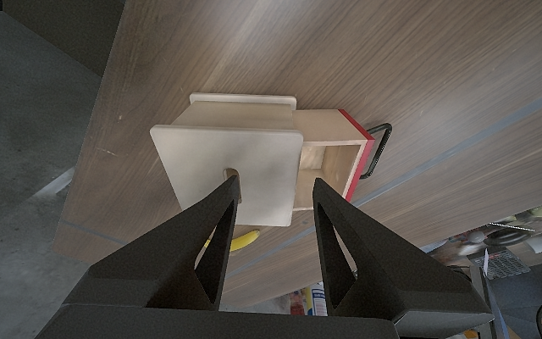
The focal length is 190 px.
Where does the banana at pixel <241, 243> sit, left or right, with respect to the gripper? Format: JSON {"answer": "left"}
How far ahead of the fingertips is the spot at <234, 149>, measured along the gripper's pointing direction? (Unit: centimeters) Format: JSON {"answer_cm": 7.5}
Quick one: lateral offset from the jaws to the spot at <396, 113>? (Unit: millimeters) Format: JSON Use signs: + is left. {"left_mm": -175}
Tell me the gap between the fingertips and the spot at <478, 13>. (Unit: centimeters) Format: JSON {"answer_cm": 29.8}
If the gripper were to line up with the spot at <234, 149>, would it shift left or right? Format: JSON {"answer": "left"}
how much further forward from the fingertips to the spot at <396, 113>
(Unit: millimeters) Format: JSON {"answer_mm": 187}
